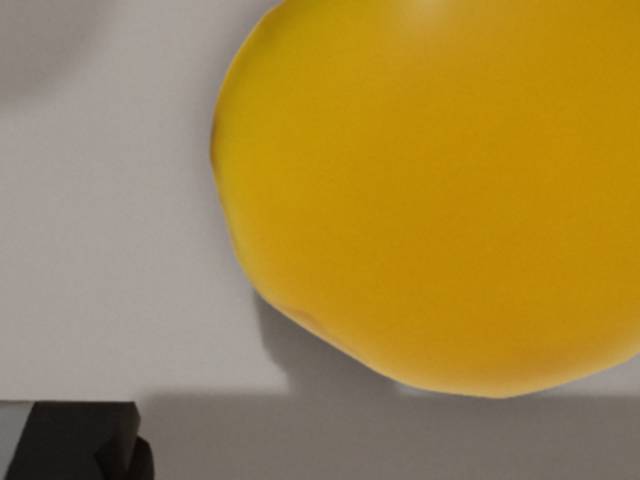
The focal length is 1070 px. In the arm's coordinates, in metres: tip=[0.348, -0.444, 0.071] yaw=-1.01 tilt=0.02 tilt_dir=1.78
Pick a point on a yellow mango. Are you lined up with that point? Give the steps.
Yellow mango: at (467, 107)
Where the gripper would land: (484, 272)
Error right in the image: about -0.003 m
Error up in the image: about 0.025 m
Image right, in the arm's axes = (cos(yaw), sin(yaw)) = (cos(-1.01), sin(-1.01)) = (0.532, -0.847)
Image up, in the arm's axes = (-sin(yaw), cos(yaw)) = (0.847, 0.532)
Move = error right * image right + error up * image up = -0.003 * (0.532, -0.847) + 0.025 * (0.847, 0.532) = (0.020, 0.016) m
New position = tip + move = (0.348, -0.444) + (0.020, 0.016) = (0.368, -0.428) m
Length of the move = sqrt(0.020^2 + 0.016^2) = 0.026 m
Lined up (within 0.02 m)? 0.026 >= 0.02, so no
